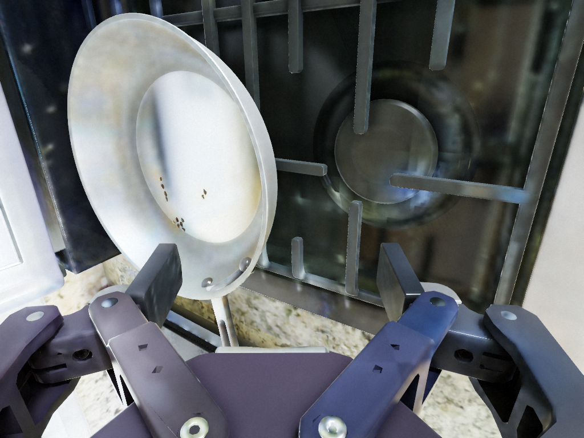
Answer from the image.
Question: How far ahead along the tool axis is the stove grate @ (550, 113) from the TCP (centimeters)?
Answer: approx. 6.7 centimeters

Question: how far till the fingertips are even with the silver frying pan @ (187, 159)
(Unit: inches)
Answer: approx. 8.8 inches

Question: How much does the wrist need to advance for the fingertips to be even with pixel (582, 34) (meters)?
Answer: approx. 0.065 meters

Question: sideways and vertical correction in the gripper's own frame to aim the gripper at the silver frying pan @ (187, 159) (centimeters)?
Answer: left: 10.7 centimeters / down: 1.5 centimeters

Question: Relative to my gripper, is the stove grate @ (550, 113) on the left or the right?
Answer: right

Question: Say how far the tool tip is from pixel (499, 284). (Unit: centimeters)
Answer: approx. 18.1 centimeters

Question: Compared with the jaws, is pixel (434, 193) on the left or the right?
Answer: right

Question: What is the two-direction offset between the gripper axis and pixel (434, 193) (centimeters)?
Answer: right: 12.4 centimeters / down: 1.9 centimeters

